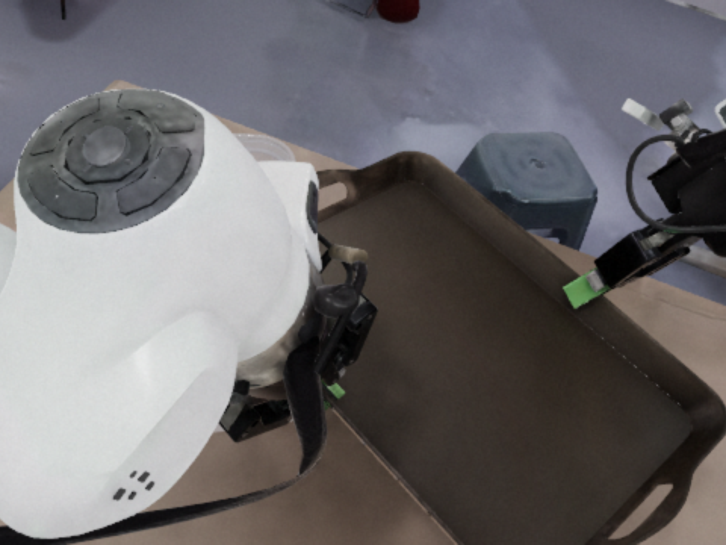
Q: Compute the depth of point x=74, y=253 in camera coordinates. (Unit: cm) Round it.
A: roughly 28 cm
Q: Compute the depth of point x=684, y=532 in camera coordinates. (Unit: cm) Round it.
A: roughly 78 cm
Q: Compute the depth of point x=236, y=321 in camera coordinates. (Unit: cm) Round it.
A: roughly 34 cm
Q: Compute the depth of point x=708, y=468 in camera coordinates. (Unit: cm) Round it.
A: roughly 84 cm
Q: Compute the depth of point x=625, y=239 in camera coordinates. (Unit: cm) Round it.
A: roughly 65 cm
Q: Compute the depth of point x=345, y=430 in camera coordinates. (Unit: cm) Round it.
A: roughly 78 cm
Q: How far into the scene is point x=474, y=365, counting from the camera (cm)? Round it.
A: roughly 67 cm
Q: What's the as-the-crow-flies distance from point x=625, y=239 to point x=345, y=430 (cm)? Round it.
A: roughly 32 cm
